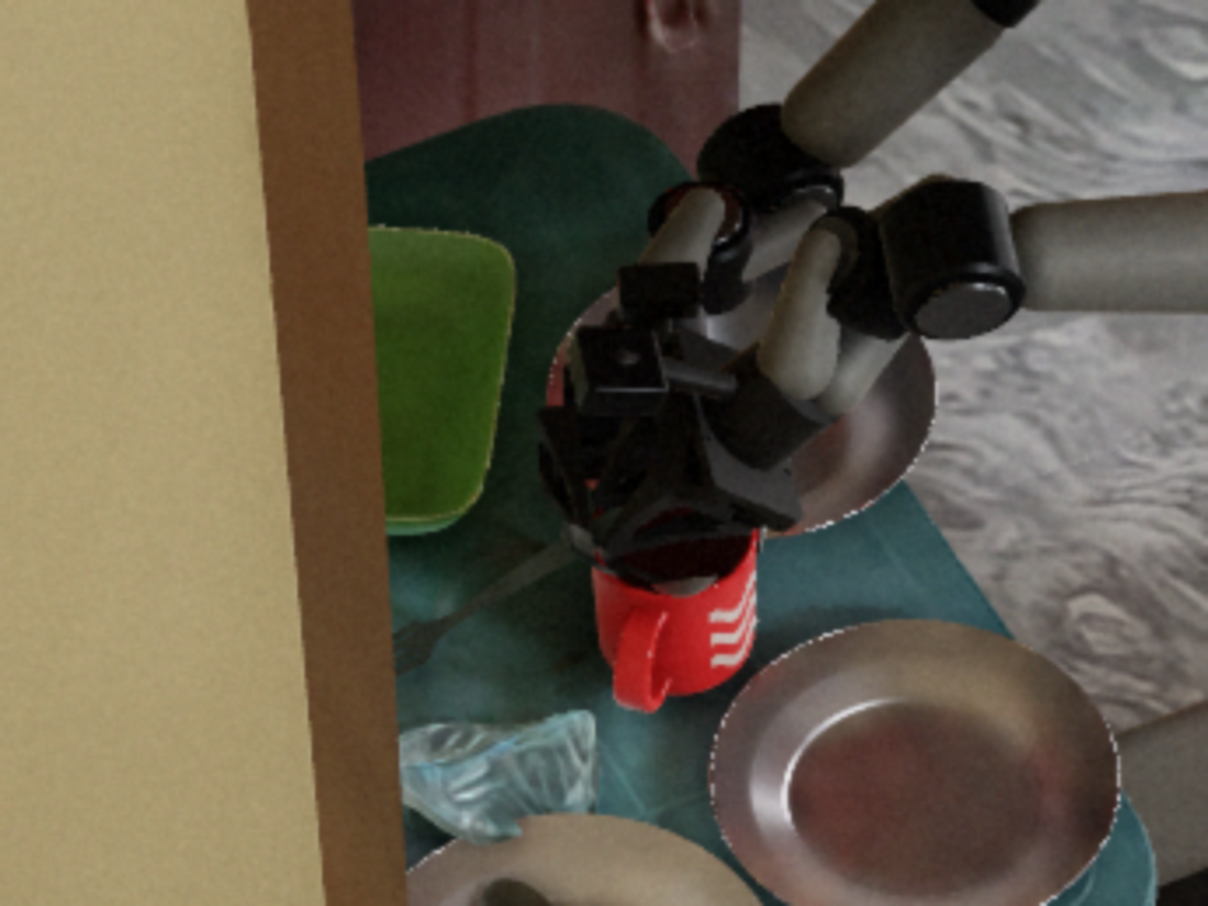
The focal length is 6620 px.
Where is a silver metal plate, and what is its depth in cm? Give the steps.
Location: (929, 792)
Endpoints: (708, 780), (1120, 780)
Size in the image = 1120 - 708 = 412 px
Physical size ~ 21.0 cm
Distance = focal length * physical size / size in the image = 6620 * 21.0 / 412 = 337.4 cm
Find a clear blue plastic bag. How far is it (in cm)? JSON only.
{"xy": [435, 764], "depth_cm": 338.2}
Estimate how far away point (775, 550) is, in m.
3.508
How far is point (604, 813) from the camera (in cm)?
339.8
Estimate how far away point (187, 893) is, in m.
2.932
